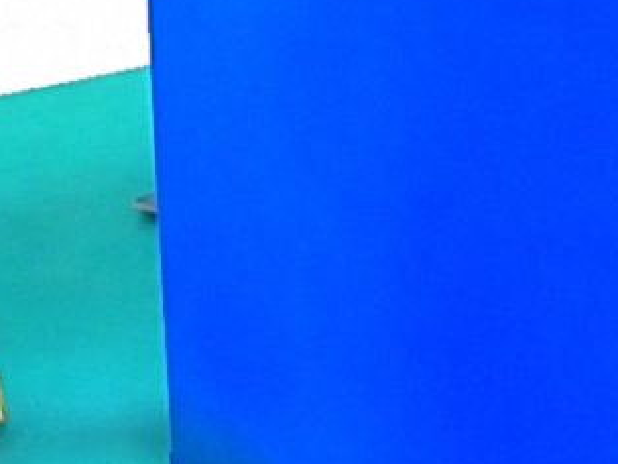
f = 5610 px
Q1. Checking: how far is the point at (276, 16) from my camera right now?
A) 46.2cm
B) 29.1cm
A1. A

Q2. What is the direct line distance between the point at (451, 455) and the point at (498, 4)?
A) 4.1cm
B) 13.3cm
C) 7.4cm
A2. A

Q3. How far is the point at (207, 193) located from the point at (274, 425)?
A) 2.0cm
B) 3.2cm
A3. A

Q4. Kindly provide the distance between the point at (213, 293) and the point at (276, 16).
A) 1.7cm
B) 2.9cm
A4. B

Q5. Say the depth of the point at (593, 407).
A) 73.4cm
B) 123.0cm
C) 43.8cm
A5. C

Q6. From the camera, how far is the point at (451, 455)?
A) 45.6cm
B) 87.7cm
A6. A

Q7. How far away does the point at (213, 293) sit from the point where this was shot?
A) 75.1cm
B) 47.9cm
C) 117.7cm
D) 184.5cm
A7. B

